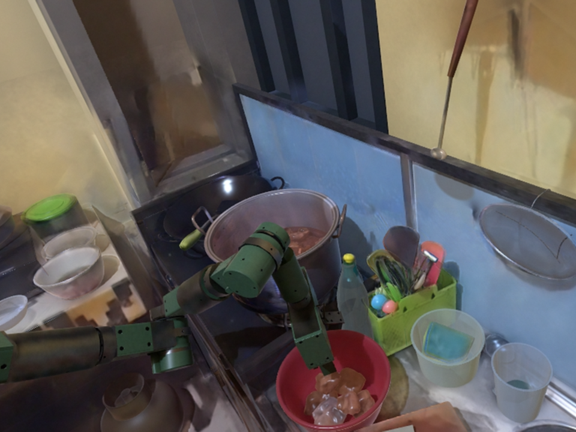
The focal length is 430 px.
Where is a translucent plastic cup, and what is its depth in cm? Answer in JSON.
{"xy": [520, 373], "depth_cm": 76.0}
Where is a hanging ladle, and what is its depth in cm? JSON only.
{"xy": [440, 153], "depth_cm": 69.0}
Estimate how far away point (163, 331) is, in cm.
75.6
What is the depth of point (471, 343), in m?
0.785
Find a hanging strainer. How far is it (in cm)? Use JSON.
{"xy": [541, 235], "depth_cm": 65.0}
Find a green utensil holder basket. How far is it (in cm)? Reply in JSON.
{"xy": [403, 311], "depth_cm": 82.3}
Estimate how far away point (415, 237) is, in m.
0.846
